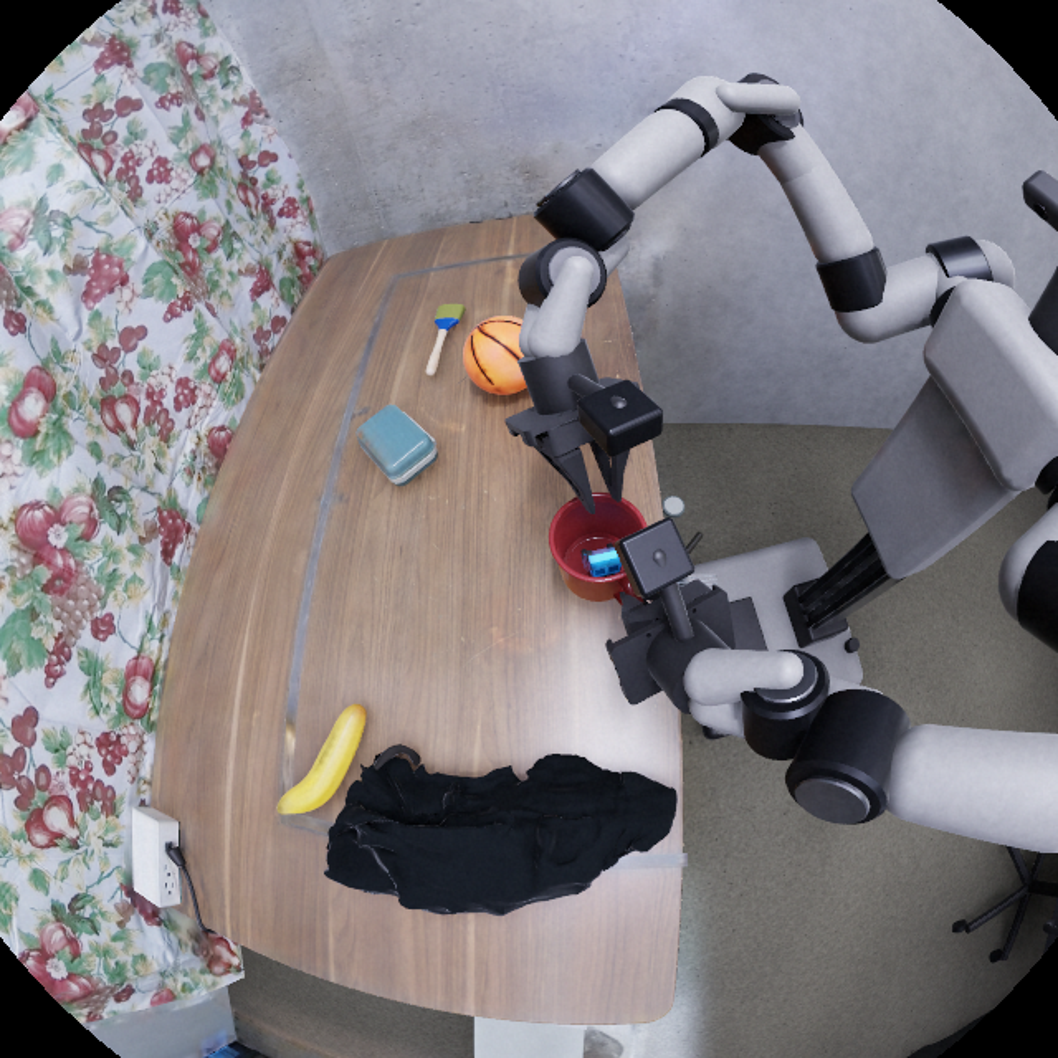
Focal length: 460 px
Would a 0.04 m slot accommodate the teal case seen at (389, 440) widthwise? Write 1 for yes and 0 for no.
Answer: 0
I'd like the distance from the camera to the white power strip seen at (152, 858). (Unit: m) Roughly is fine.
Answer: Approx. 0.36 m.
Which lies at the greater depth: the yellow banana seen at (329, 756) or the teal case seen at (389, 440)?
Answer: The teal case.
